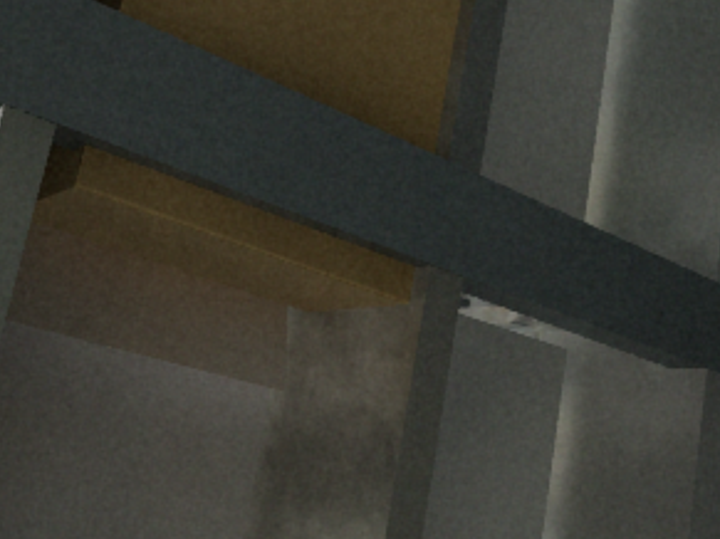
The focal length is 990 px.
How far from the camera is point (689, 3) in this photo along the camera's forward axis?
1.30 metres

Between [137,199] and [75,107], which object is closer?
[75,107]

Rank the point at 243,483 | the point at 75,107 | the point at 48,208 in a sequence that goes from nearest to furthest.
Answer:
the point at 75,107, the point at 48,208, the point at 243,483

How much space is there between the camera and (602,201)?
131.7cm

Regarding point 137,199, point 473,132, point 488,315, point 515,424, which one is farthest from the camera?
point 488,315

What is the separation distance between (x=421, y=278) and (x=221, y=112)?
247mm

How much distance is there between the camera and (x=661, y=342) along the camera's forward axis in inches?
42.61

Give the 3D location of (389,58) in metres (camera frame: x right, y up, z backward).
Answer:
(0.026, 0.193, -0.913)

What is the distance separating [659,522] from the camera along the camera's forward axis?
3.669ft

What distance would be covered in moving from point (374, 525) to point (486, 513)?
1.165ft

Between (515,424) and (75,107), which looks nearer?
(75,107)

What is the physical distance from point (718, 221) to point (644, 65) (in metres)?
0.26

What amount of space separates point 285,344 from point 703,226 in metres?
0.51

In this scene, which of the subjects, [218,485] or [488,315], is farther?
[488,315]

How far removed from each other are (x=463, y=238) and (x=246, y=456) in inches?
12.55

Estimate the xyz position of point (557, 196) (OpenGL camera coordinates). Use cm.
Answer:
(24.9, 9.3, -129.4)

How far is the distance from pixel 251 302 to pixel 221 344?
2.47 inches

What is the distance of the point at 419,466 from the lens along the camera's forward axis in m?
0.87

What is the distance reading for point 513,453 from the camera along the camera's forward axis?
1.21m

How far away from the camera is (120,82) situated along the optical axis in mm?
717

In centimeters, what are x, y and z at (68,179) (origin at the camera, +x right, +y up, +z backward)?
(-21.9, 6.8, -73.1)

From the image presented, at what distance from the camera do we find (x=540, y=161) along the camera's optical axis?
1284mm

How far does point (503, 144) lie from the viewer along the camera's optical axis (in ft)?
4.11
